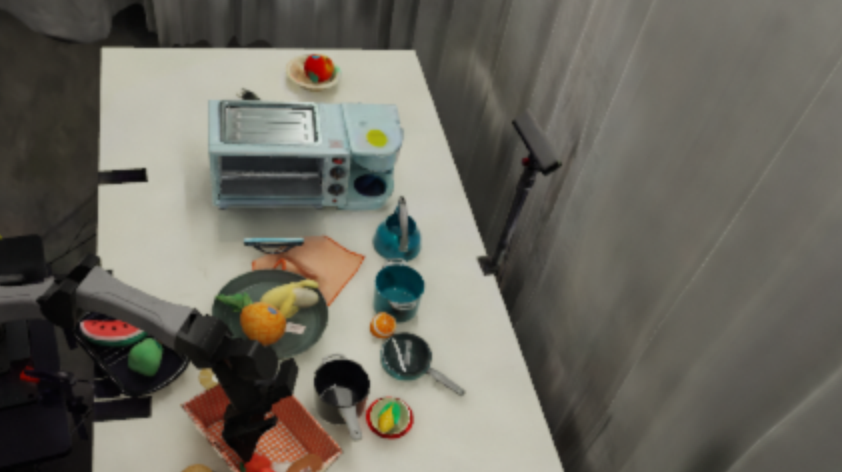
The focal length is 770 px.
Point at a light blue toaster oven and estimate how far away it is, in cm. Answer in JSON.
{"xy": [347, 173], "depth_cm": 184.4}
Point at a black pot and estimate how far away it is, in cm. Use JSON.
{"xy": [331, 391], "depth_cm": 163.7}
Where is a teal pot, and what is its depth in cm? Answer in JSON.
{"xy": [393, 293], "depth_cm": 182.8}
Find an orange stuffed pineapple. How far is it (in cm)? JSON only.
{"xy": [265, 329], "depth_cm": 161.6}
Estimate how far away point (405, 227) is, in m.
1.81
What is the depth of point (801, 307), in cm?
105.8
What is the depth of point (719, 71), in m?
1.18
